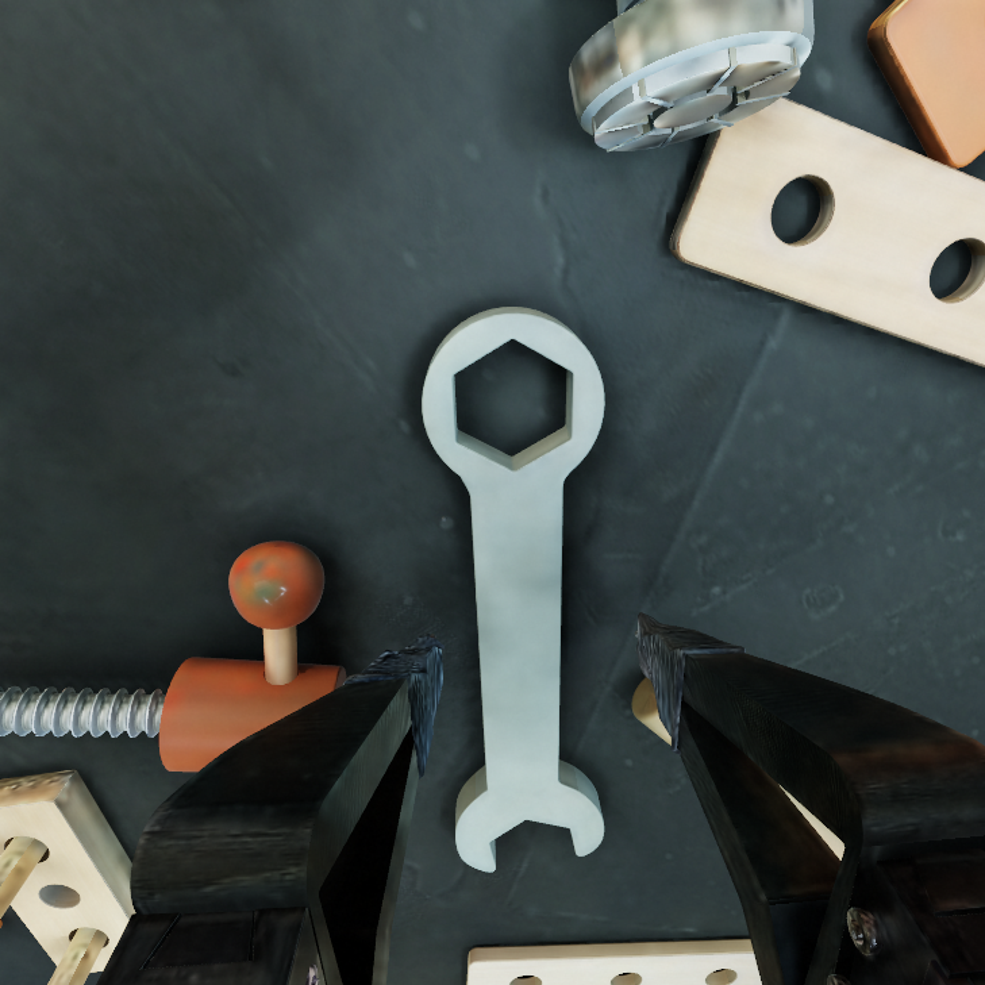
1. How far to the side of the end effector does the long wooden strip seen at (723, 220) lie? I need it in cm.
3.4 centimetres to the right
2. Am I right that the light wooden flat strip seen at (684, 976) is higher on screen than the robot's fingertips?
no
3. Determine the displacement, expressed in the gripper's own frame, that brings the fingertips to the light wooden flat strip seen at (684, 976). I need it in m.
0.056 metres to the right; 0.161 metres down; 0.007 metres forward
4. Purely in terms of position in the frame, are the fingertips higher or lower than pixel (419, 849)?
higher
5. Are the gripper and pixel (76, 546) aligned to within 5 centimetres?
no
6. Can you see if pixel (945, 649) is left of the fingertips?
no
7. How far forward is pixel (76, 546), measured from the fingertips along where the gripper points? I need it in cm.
1.2 centimetres
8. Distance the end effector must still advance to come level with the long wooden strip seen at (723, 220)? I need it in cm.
0.7 centimetres
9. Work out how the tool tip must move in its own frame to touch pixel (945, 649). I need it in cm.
11.7 centimetres to the right; 1.9 centimetres down; 1.4 centimetres forward
